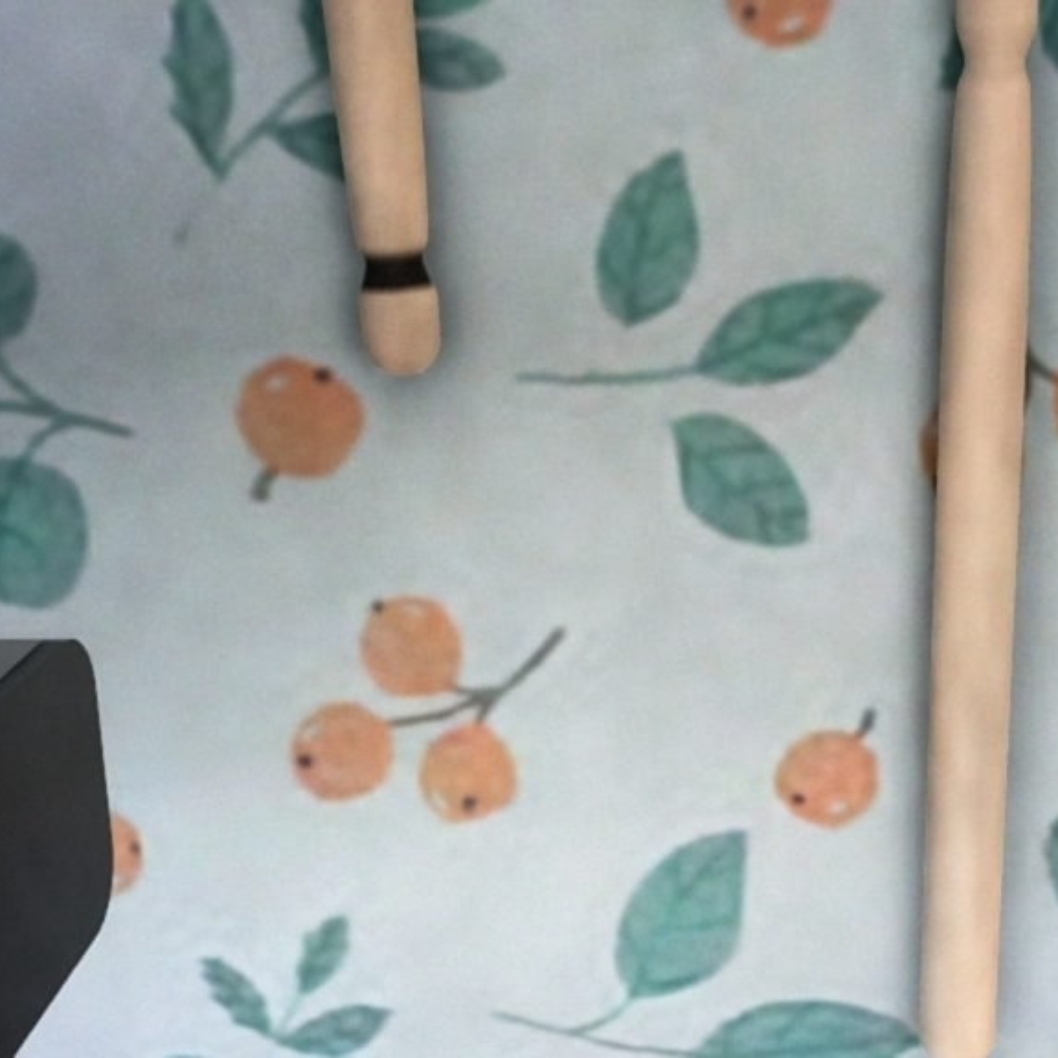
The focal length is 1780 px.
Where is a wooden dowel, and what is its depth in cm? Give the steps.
Position in the image: (952, 998)
Edges: (935, 527), (1017, 530)
Apparent size = sqrt((1017 - 935)**2 + (530 - 527)**2) = 82 px
Physical size ~ 1.6 cm
Distance from the camera = focal length * physical size / apparent size = 1780 * 1.6 / 82 = 34.7 cm
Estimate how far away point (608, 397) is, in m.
0.36
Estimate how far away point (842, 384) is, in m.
0.36
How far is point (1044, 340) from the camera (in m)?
0.36
